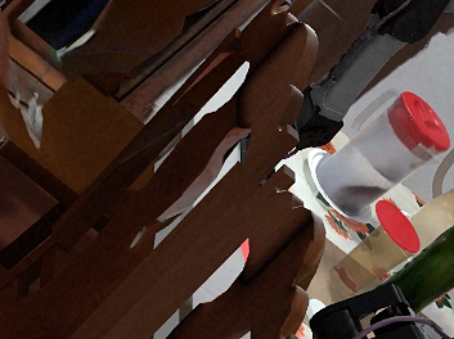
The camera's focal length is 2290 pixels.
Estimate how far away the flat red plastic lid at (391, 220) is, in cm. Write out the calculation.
Physical size ≈ 10.5 cm
Edges: (375, 204), (419, 247)
Size in pixels = √((419 − 375)² + (247 − 204)²) = 62 px
Distance from the camera = focal length × physical size / size in pixels = 2290 × 10.5 / 62 = 387.8 cm
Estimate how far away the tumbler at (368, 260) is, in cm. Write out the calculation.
Physical size ≈ 6.5 cm
Edges: (357, 244), (379, 277)
Size in pixels = √((379 − 357)² + (277 − 244)²) = 40 px
Distance from the camera = focal length × physical size / size in pixels = 2290 × 6.5 / 40 = 372.1 cm
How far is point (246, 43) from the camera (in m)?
3.64
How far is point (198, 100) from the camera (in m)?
3.72
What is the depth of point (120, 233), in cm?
364.4
